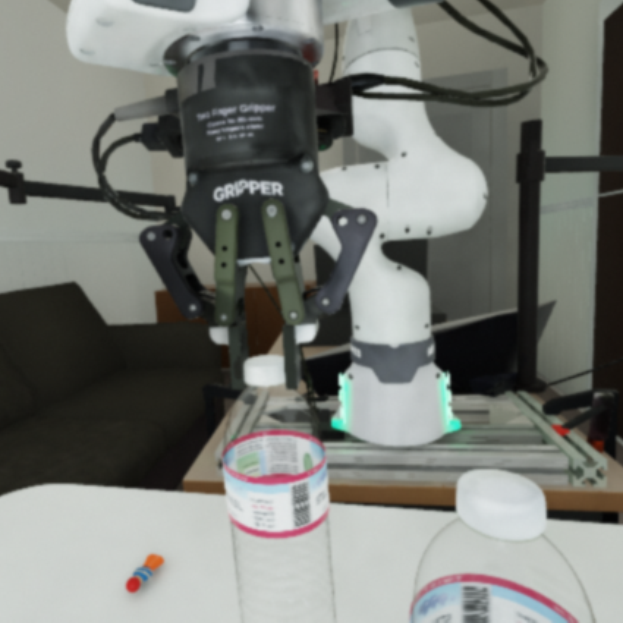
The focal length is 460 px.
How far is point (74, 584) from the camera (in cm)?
40.4
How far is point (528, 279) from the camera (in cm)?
79.6
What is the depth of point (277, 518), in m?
0.26
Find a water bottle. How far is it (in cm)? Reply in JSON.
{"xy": [271, 544], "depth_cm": 26.1}
